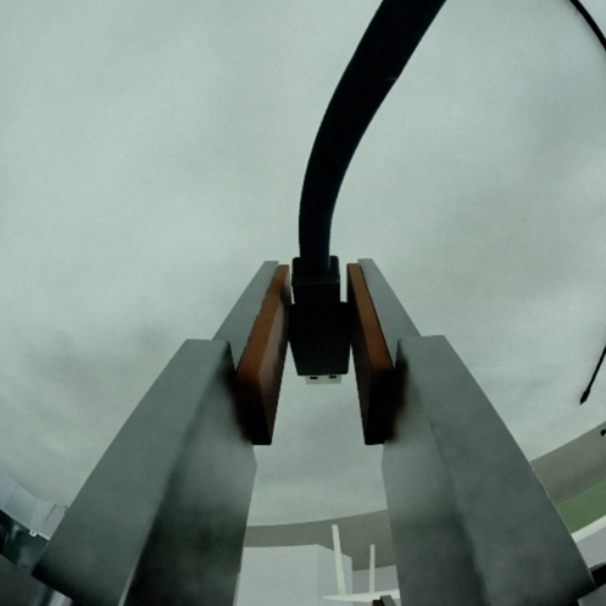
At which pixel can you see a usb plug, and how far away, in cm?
[329, 321], 7.2 cm

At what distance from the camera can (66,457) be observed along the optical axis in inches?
20.76

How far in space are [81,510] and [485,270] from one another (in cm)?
27.4

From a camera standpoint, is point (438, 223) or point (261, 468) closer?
point (438, 223)

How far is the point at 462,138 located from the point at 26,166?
1.169 ft

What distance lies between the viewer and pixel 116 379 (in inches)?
13.19

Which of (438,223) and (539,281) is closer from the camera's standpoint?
(438,223)

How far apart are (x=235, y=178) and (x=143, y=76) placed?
0.103 metres

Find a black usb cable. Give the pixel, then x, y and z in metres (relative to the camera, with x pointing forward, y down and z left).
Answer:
[368, 76], at (0.028, -0.024, -0.007)

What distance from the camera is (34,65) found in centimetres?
14.6

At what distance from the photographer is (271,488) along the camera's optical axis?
0.464 metres

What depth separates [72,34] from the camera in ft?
0.449

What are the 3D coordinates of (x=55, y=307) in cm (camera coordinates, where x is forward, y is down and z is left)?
(28.1, 1.0, 26.9)

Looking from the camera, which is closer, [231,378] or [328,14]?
[231,378]

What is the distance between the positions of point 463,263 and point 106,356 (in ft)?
1.203

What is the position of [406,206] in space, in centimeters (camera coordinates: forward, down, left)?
(20.9, -6.6, -7.2)

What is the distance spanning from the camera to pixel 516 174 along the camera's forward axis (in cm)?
18.6

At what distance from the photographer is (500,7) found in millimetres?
119

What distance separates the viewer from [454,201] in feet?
0.667
